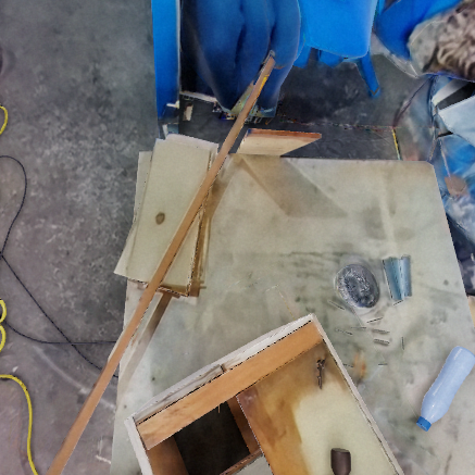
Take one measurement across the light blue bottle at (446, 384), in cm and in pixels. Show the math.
Physical size ≈ 21.2 cm
Edge pixels: (426, 419), (467, 350)
Size in pixels = √((467 - 426)² + (419 - 350)²) = 80 px
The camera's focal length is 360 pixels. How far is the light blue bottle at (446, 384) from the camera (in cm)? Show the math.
Distance from the camera = focal length × physical size / size in pixels = 360 × 21.2 / 80 = 95.4 cm
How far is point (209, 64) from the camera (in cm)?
153.4
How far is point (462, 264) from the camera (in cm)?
169.7
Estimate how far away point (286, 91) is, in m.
1.963
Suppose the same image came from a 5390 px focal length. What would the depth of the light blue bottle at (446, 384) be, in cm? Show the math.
Distance from the camera = focal length × physical size / size in pixels = 5390 × 21.2 / 80 = 1428.3 cm
